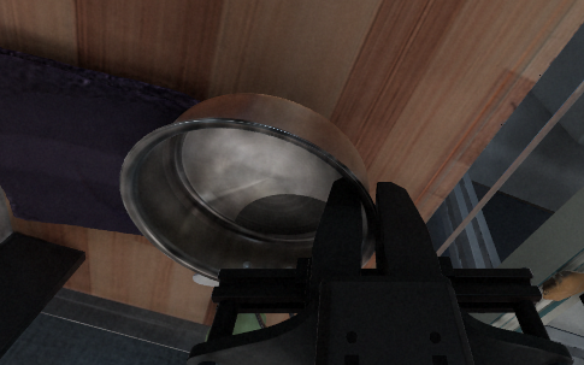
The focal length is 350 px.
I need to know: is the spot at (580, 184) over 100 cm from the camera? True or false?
false

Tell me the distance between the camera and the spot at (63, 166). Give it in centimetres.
Looking through the camera, the spot at (63, 166) is about 21 cm away.

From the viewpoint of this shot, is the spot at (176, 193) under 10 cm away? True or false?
false

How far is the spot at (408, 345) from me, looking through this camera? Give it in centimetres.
The spot at (408, 345) appears at a camera distance of 6 cm.

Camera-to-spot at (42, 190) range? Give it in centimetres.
From where the picture was taken, the spot at (42, 190) is about 22 cm away.

